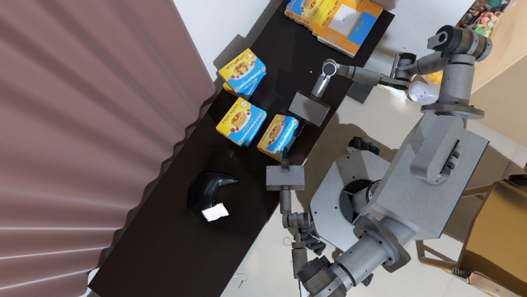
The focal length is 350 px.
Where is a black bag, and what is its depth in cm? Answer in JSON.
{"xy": [204, 184], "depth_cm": 149.1}
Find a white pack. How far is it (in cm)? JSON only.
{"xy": [216, 212], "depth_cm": 147.3}
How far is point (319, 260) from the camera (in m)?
0.904
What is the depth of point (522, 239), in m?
1.581
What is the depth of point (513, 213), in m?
1.608
